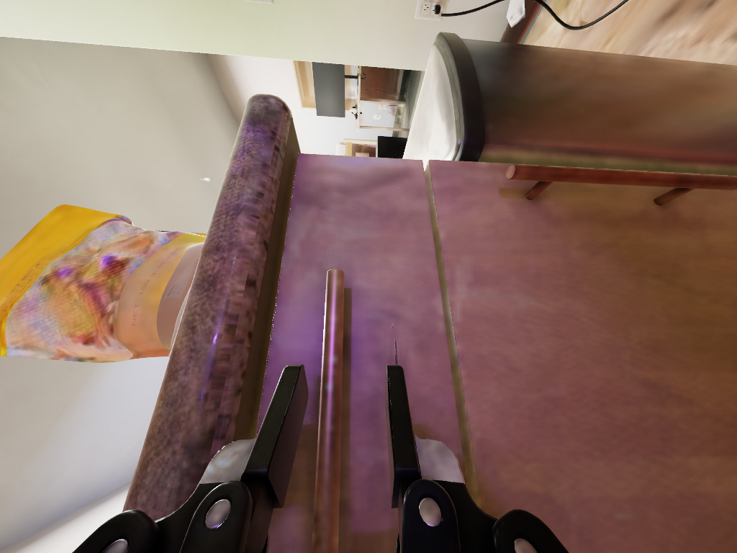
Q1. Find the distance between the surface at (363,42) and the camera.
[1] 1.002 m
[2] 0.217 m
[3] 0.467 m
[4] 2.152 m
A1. 1

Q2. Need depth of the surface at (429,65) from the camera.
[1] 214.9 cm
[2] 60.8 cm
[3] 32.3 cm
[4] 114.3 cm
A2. 3

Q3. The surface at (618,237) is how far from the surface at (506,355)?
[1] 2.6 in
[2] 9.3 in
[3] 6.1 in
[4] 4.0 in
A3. 3

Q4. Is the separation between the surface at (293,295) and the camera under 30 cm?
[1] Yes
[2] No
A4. 1

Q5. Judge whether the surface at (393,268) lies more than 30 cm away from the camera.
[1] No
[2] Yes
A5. 1

